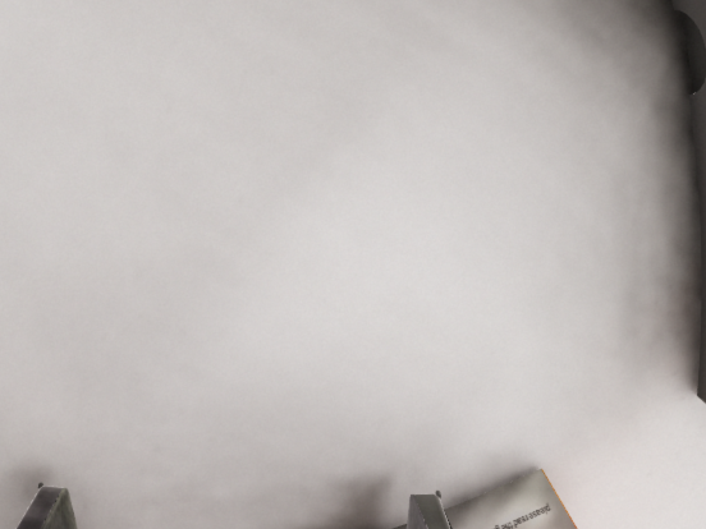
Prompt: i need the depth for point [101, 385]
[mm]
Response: 135 millimeters

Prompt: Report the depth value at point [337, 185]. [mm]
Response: 126 millimeters

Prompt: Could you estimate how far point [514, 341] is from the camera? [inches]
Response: 5.6 inches

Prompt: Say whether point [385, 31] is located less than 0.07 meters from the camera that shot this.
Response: No

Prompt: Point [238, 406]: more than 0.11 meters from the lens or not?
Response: Yes

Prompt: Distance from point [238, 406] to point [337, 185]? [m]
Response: 0.059 meters

